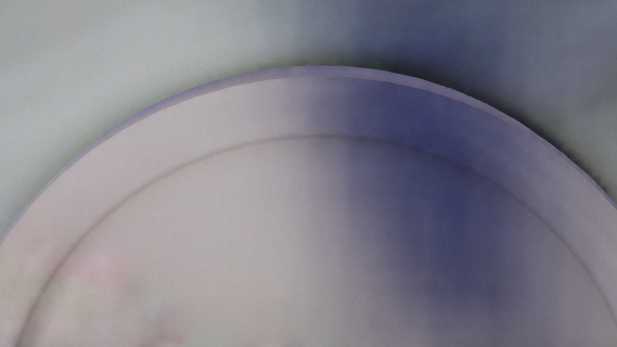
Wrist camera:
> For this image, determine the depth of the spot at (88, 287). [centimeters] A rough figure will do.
roughly 12 centimeters
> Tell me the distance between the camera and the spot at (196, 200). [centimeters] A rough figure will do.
roughly 12 centimeters
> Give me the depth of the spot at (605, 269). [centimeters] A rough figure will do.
roughly 12 centimeters
